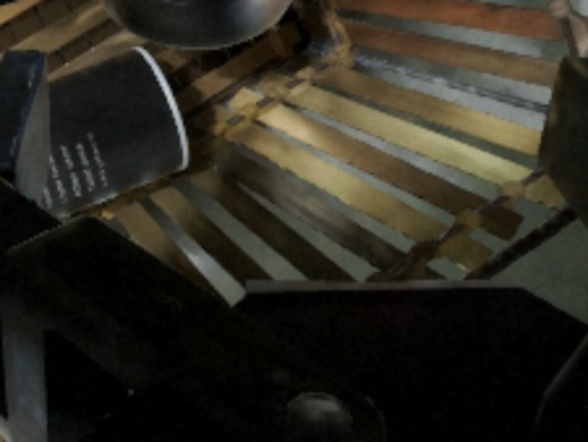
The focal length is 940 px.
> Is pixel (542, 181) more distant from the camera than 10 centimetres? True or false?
true
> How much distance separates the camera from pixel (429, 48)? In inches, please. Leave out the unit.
11.8
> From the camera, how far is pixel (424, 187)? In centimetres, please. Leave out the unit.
28.4
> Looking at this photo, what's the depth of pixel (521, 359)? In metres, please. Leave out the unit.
0.097
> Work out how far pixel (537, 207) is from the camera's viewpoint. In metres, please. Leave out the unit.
0.407
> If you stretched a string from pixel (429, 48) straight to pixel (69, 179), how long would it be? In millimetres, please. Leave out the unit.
122
